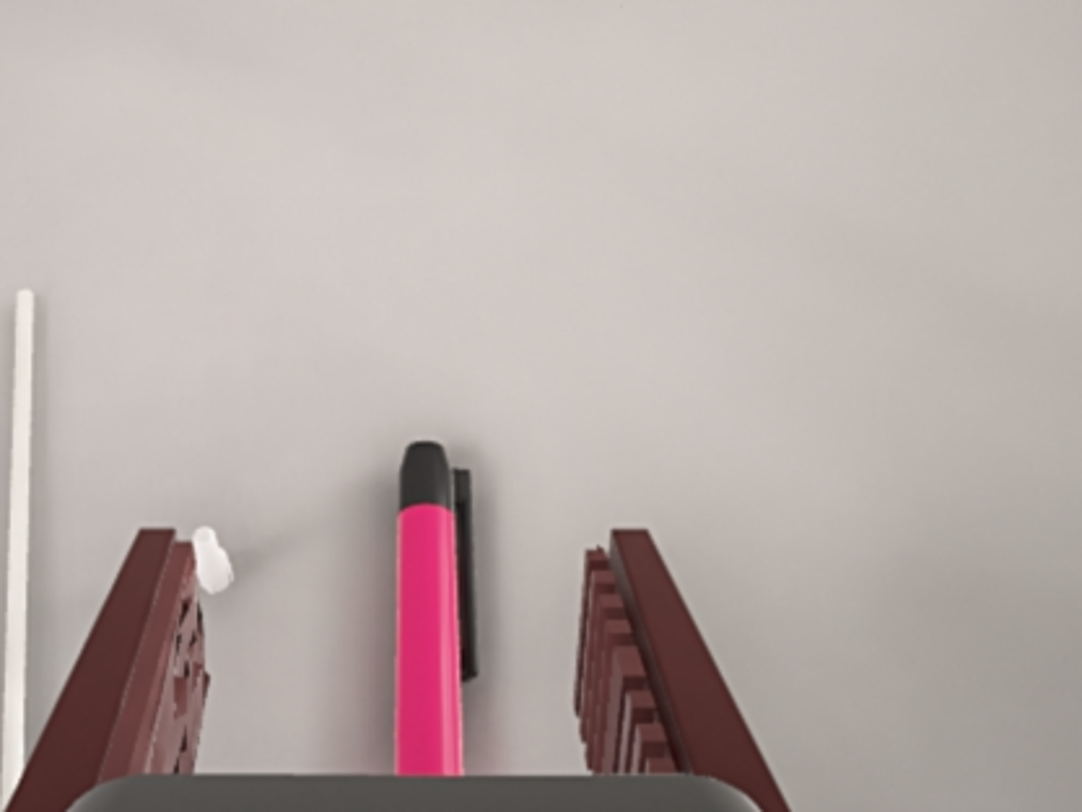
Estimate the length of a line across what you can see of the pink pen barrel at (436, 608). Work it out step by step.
True size ≈ 1.3 cm
Opposite edges: (397, 608), (477, 608)
Size in pixels = 477 - 397 = 80 px
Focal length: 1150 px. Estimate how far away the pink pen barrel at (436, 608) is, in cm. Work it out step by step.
Depth = focal length * true size / size in pixels = 1150 * 1.3 / 80 = 18.7 cm
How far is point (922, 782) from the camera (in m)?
0.175
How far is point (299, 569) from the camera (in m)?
0.194
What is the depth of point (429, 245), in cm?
23.4
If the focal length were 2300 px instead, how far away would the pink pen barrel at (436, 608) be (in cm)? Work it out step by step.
Depth = focal length * true size / size in pixels = 2300 * 1.3 / 80 = 37.4 cm
